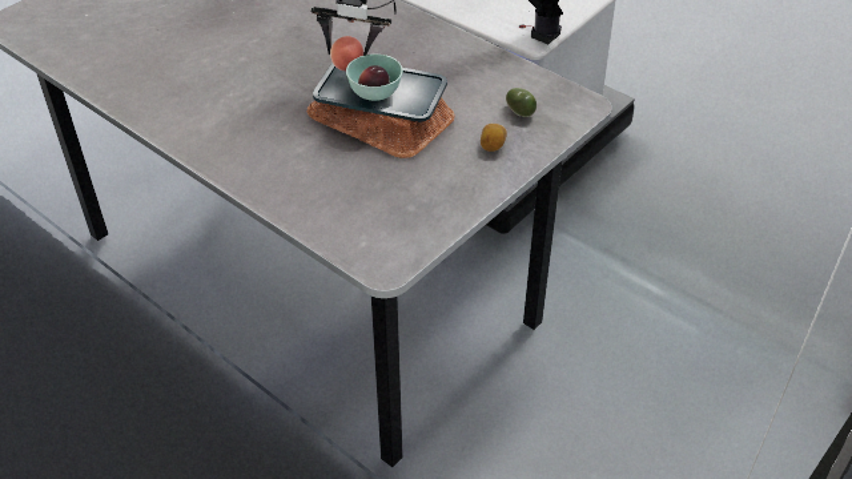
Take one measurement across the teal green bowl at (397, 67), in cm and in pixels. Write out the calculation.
Physical span: about 11.4 cm
Edge pixels: (347, 77), (400, 77)
Span in pixels = 400 - 347 = 53 px
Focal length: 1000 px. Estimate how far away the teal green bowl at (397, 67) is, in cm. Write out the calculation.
Depth = focal length * physical span / span in pixels = 1000 * 11.4 / 53 = 215.1 cm
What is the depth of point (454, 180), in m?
2.074
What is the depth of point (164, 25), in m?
2.486
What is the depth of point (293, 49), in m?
2.411
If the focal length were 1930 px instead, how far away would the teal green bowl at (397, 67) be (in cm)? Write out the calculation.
Depth = focal length * physical span / span in pixels = 1930 * 11.4 / 53 = 415.1 cm
